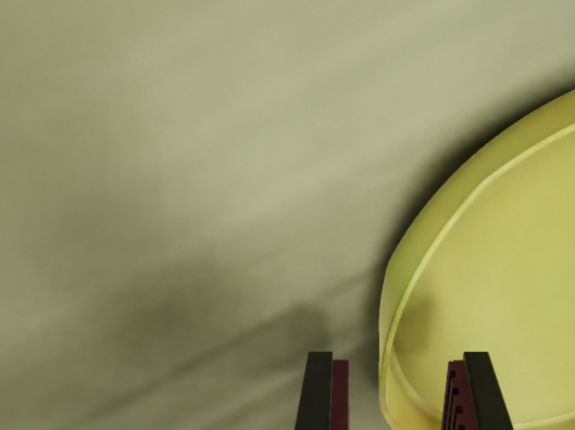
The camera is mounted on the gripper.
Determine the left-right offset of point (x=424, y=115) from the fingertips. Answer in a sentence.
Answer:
The lateral move that lines the hand up with point (x=424, y=115) is 5 mm right.
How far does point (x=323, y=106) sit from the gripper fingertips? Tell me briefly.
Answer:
Distance from the fingertips to point (x=323, y=106): 58 mm.
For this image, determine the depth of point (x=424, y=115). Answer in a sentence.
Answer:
In this image, the depth of point (x=424, y=115) is roughly 122 mm.
